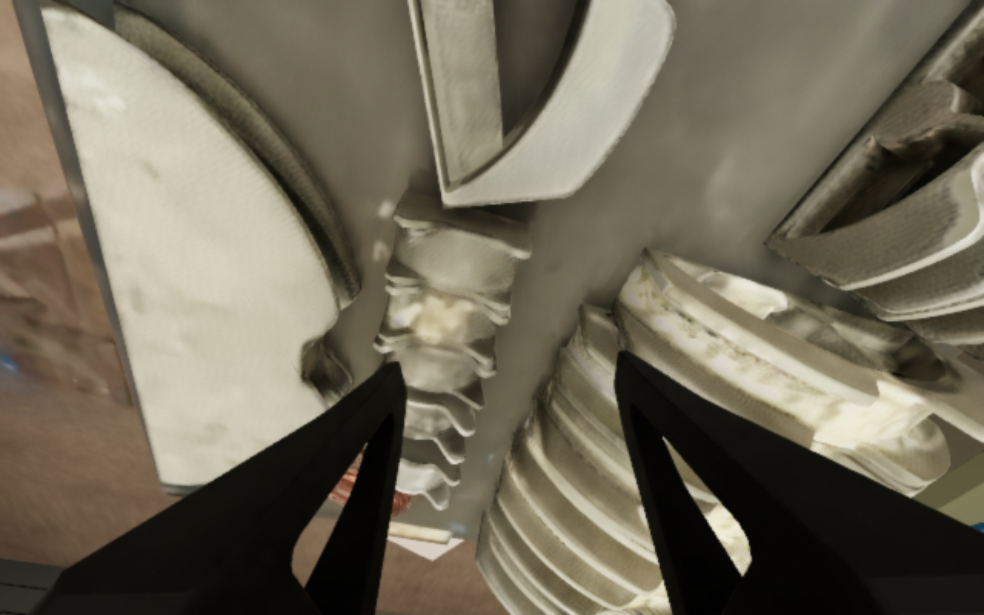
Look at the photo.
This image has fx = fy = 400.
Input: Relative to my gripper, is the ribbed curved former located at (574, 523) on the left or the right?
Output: Right.
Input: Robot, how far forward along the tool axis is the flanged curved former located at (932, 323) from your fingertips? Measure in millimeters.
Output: 42 millimeters.
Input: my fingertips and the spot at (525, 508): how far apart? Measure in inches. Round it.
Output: 6 inches.
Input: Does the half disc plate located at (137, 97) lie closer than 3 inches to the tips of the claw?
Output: No.
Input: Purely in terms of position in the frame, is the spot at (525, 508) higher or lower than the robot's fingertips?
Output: Lower.
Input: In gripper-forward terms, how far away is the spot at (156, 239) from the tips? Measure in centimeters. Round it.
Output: 5 centimeters.
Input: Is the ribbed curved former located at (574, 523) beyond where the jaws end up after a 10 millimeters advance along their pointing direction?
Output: Yes.
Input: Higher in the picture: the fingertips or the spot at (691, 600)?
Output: The fingertips.
